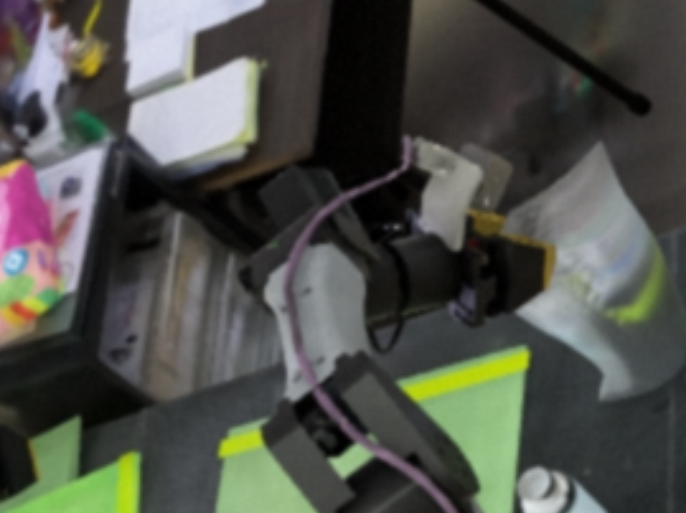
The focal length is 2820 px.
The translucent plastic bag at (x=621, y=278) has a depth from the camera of 2.3 m.
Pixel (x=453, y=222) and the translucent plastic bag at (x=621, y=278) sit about 0.2 m from each other.
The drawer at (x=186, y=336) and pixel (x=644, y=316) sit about 0.8 m from each other.
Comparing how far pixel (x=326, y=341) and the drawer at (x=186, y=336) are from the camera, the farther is the drawer at (x=186, y=336).
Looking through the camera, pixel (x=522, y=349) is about 2.5 m away.
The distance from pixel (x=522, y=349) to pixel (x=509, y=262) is 0.3 m.
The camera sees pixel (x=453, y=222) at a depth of 2.2 m.
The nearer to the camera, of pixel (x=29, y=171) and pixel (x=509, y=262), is pixel (x=509, y=262).
